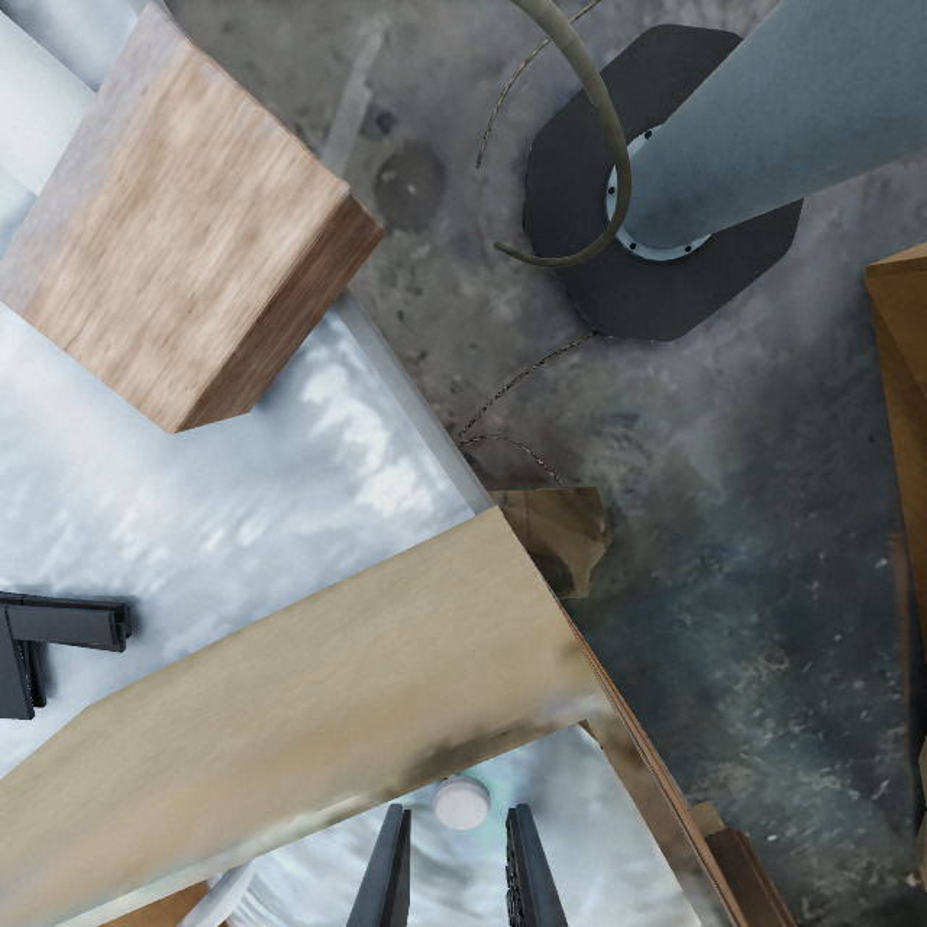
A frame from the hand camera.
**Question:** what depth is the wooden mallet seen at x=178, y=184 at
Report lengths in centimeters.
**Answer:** Its depth is about 12.1 centimeters.

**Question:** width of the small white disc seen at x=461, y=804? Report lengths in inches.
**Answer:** Somewhere near 0.6 inches.

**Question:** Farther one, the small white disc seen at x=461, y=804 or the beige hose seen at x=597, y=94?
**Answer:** That's the beige hose.

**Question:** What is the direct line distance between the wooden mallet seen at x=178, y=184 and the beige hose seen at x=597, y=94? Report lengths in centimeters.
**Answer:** My estimate is 32.6 centimeters.

